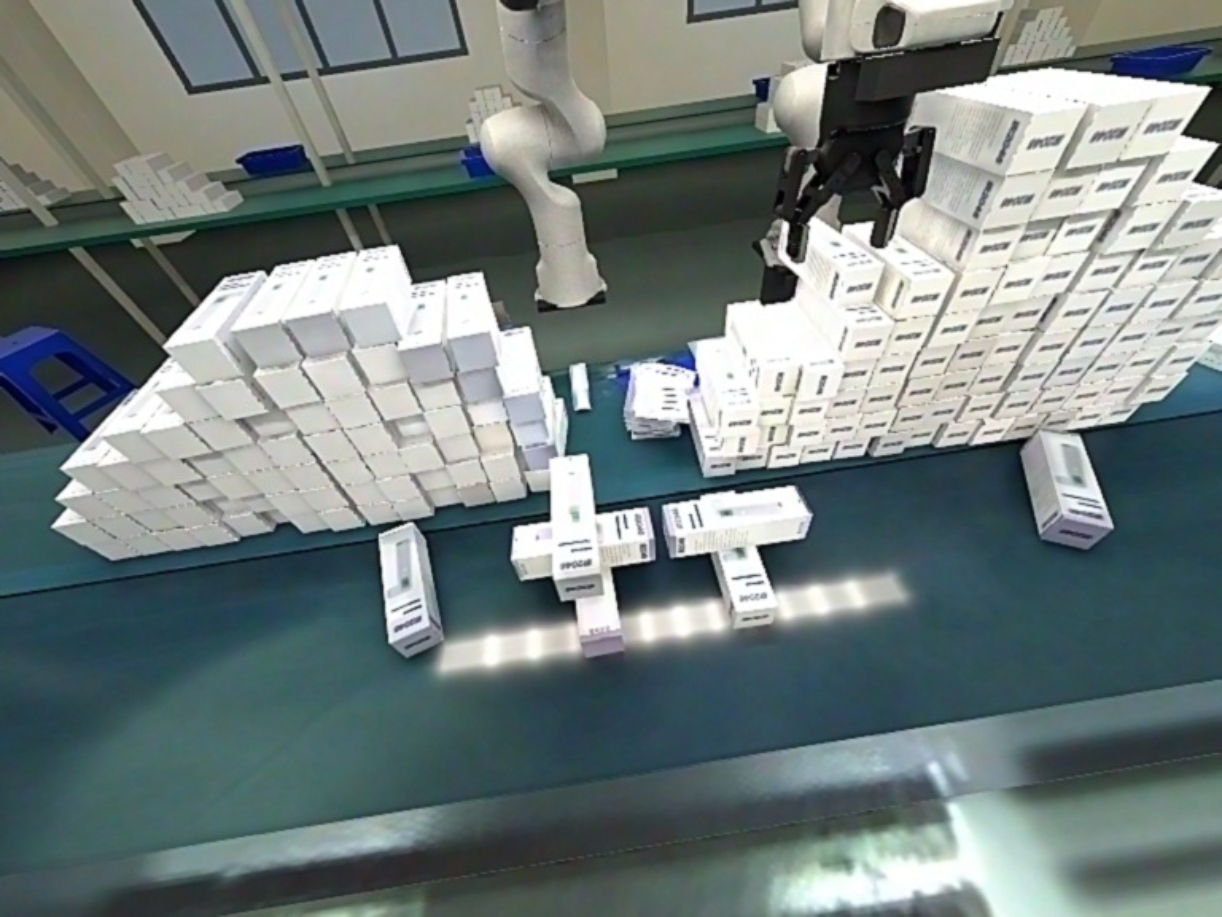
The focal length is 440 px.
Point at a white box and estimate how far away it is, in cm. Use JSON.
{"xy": [467, 333], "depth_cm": 49.7}
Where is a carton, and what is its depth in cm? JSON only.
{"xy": [858, 330], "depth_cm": 51.5}
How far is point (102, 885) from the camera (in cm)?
41.6
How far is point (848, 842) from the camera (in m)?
0.389
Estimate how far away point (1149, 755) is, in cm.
40.7
